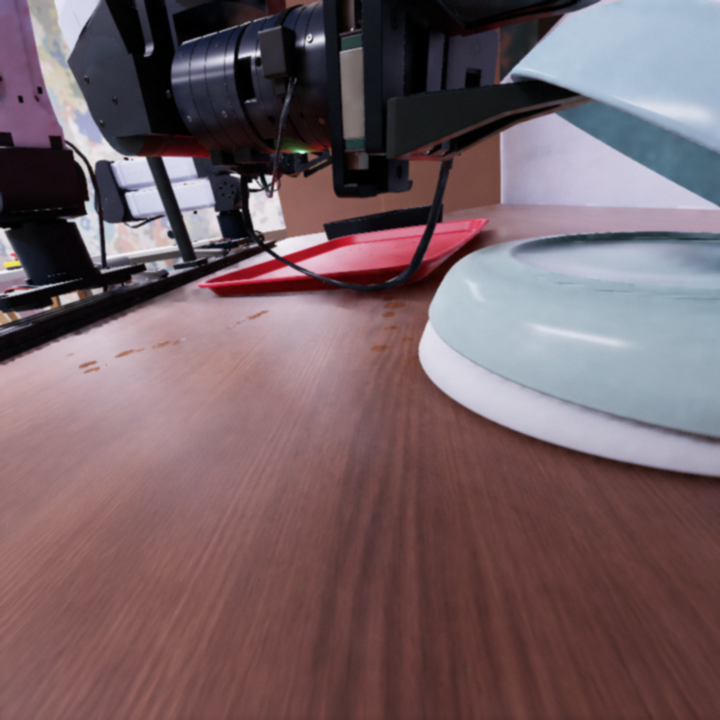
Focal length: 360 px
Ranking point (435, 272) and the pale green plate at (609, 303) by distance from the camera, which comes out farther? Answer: point (435, 272)
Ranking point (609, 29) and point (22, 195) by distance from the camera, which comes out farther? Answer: point (22, 195)
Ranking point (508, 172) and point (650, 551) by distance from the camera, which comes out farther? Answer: point (508, 172)
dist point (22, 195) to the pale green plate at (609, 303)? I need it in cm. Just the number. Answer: 48.0
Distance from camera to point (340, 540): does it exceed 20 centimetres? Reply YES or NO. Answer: NO.
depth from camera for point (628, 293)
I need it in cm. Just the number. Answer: 10.4
